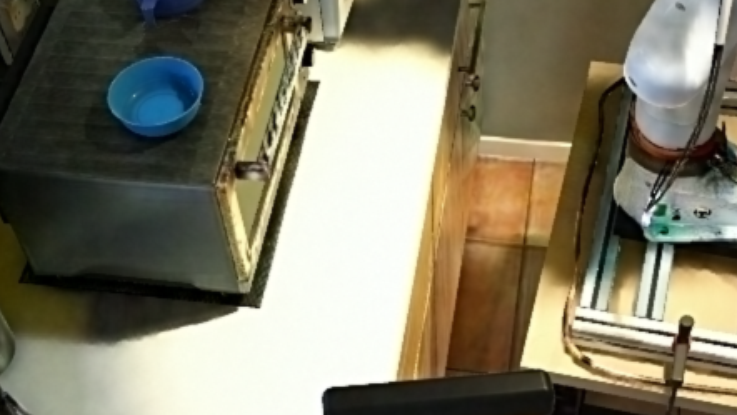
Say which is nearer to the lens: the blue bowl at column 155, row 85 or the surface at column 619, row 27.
the blue bowl at column 155, row 85
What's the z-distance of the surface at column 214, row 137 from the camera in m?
1.41 metres
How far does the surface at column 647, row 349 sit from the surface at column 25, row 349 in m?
0.86 metres
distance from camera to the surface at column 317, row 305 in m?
1.56 metres
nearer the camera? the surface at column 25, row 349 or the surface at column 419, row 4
the surface at column 25, row 349
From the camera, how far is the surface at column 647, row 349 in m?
1.65 metres
